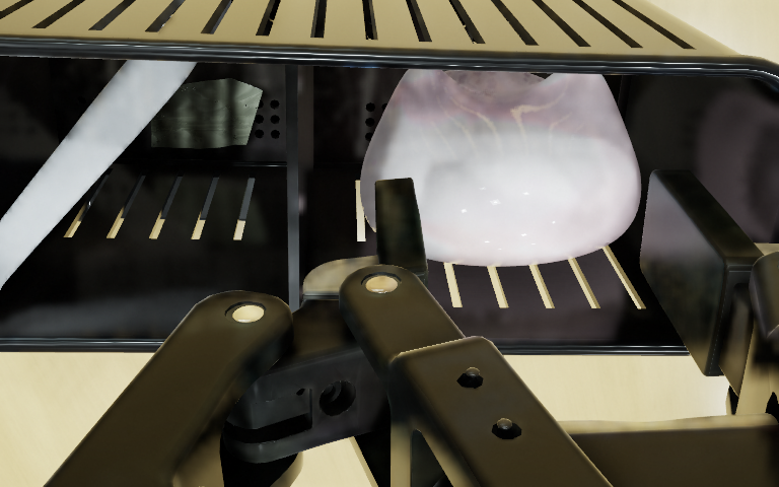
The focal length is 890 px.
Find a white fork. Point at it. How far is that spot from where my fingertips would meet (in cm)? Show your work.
Where the fingertips would meet: at (526, 213), depth: about 17.3 cm
White fork: at (122, 111), depth: about 20.8 cm
Forward = object depth - fingertip depth = 20.8 - 17.3 = 3.5 cm
Right of the fingertips: about -8.9 cm
Down from the fingertips: about -2.5 cm
Straight-line distance = sqrt(forward^2 + right^2 + down^2) = sqrt(3.5^2 + (-8.9)^2 + (-2.5)^2) = 9.9 cm
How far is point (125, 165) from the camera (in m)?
0.253
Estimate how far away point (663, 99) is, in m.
0.227
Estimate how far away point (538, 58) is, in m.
0.153
